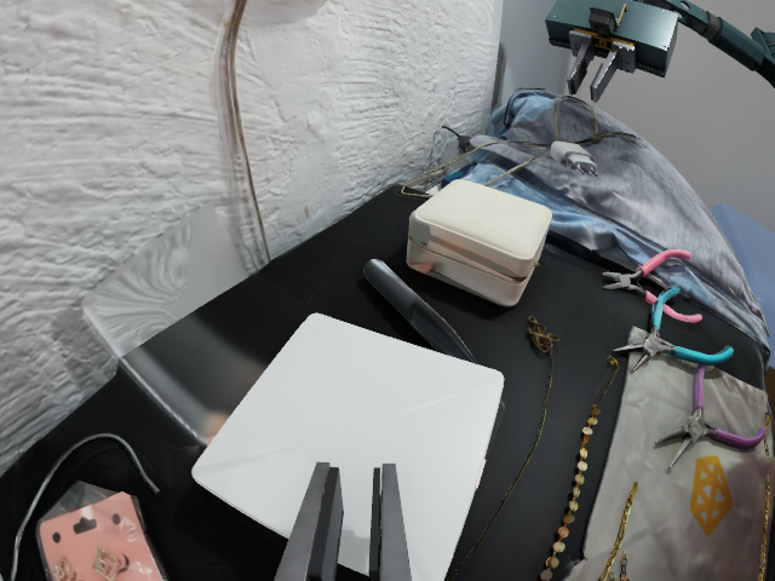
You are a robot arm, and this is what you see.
sideways alignment to the cream jewellery case at pixel (x=499, y=247) (inches; count right as positive)	3.4
fingers to the white plug charger at pixel (x=585, y=162) forward along the gripper's axis (inches)	11.8
end effector tip to the tangled necklace distance (inches)	6.9
TCP delta to the rumpled grey cloth at pixel (x=639, y=180) (inches; positive means right and up and forward)	[11.8, 5.2, 10.5]
hand lateral shift for the teal handled pliers at pixel (x=649, y=351) (inches; count right as positive)	8.0
gripper tip distance to the grey cord (inches)	6.4
